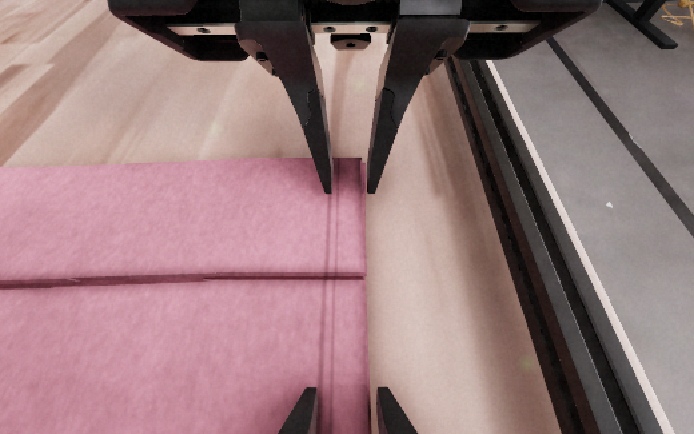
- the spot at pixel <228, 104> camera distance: 0.20 metres
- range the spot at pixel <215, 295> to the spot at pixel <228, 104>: 0.16 metres
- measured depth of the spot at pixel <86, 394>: 0.10 metres
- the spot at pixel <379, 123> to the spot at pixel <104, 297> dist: 0.15 metres
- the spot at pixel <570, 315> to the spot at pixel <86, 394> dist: 0.19 metres
